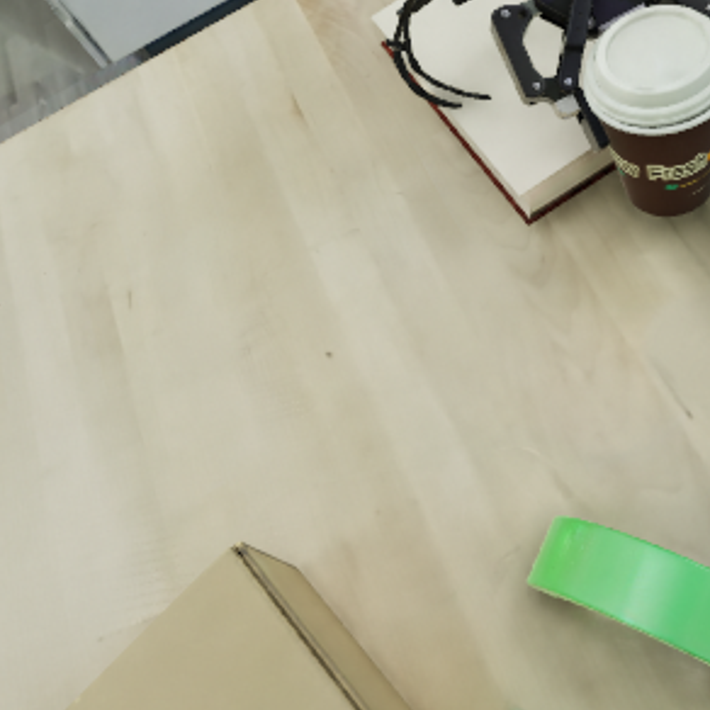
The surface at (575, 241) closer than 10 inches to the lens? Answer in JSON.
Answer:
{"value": false}
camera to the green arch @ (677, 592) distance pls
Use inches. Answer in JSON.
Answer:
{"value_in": 15.9}
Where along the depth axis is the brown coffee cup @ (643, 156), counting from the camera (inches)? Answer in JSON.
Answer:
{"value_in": 19.2}
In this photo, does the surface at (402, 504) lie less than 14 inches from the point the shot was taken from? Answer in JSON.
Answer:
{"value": false}
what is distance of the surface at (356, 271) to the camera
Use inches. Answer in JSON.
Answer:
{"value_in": 25.0}
